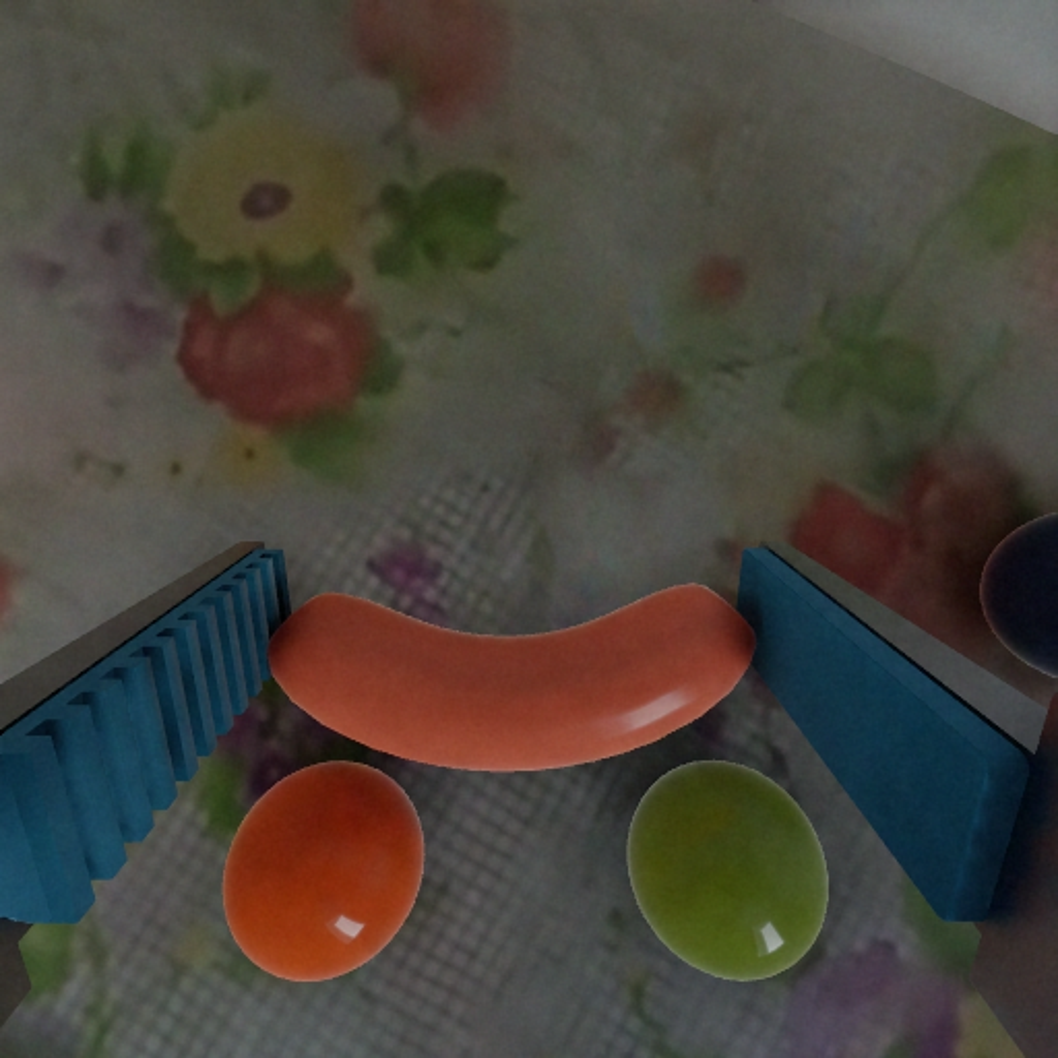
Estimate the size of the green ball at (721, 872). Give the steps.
True size: about 3.1 cm
Edge pixels: (642, 912), (811, 828)
Apparent size = sqrt((811 - 642)^2 + (912 - 828)^2) = 189 px
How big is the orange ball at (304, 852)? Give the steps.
True size: about 3.1 cm
Edge pixels: (255, 803), (390, 939)
Apparent size = sqrt((390 - 255)^2 + (939 - 803)^2) = 192 px
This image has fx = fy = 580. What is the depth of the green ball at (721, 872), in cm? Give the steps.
Distance from the camera = focal length * true size / apparent size = 580 * 3.1 / 189 = 9.5 cm
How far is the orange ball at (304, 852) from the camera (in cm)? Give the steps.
Distance from the camera = focal length * true size / apparent size = 580 * 3.1 / 192 = 9.4 cm
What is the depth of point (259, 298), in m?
0.133
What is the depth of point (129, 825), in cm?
5.3
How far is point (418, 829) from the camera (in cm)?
10.2
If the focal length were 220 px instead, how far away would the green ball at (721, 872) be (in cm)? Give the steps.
Distance from the camera = focal length * true size / apparent size = 220 * 3.1 / 189 = 3.6 cm
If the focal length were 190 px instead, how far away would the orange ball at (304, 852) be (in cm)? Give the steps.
Distance from the camera = focal length * true size / apparent size = 190 * 3.1 / 192 = 3.1 cm
